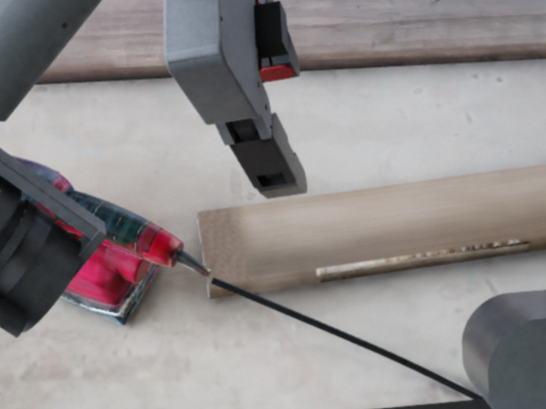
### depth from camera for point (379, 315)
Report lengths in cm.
124.7 centimeters

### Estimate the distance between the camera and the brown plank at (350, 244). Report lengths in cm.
126.1 centimeters

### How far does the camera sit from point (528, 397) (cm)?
40.6 centimeters

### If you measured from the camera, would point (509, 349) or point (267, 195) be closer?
point (509, 349)

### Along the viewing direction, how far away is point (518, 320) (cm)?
40.6 centimeters

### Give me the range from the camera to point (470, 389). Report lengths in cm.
120.4 centimeters

